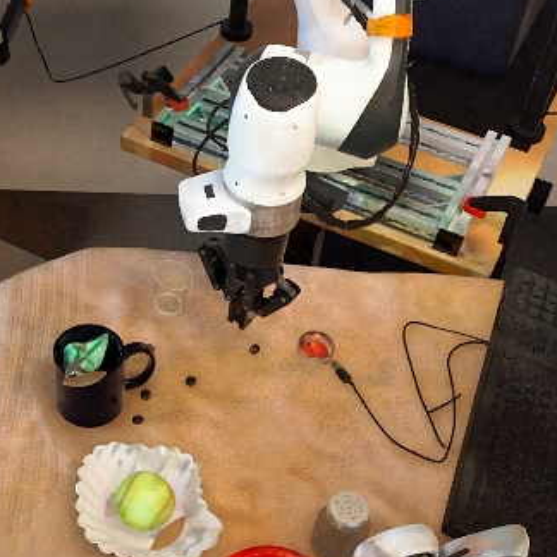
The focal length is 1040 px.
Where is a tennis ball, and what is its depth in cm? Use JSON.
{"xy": [141, 502], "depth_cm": 109.3}
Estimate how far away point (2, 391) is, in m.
1.259
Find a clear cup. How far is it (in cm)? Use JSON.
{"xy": [171, 301], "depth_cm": 132.7}
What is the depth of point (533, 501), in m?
1.169
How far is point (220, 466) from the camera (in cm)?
119.9
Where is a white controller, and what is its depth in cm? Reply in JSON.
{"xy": [379, 552], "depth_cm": 104.8}
